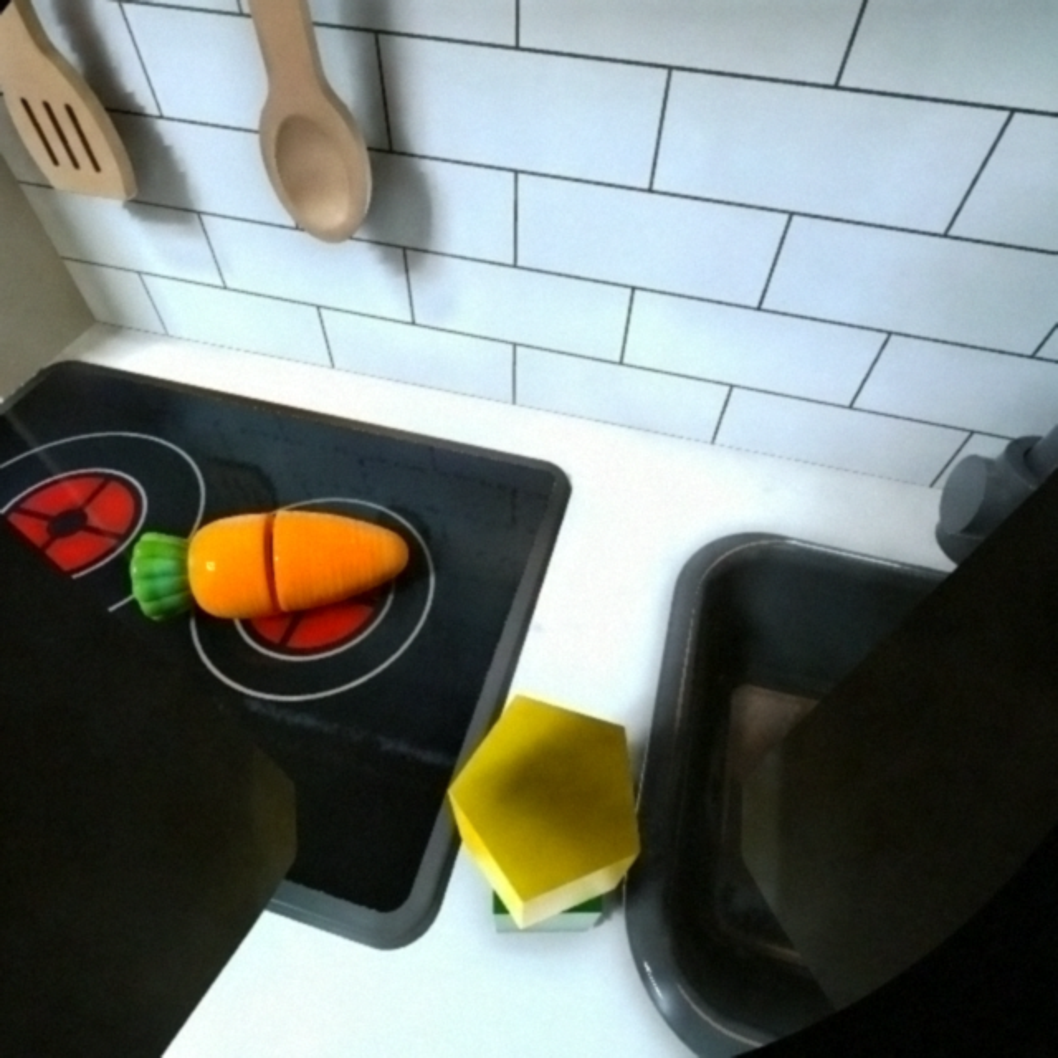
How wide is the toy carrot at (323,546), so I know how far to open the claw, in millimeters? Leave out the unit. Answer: 30
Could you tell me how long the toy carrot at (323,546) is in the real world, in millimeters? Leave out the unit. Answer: 47
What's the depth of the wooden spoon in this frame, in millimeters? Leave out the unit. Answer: 221
